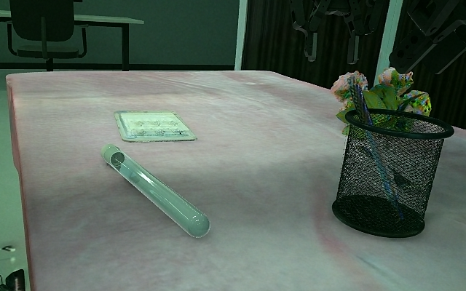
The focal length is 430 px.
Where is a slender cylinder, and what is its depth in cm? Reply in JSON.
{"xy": [145, 183], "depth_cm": 40.9}
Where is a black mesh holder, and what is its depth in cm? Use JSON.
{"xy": [362, 220], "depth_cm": 38.1}
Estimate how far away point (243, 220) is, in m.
0.389
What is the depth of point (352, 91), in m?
0.409
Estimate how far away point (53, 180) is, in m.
0.443
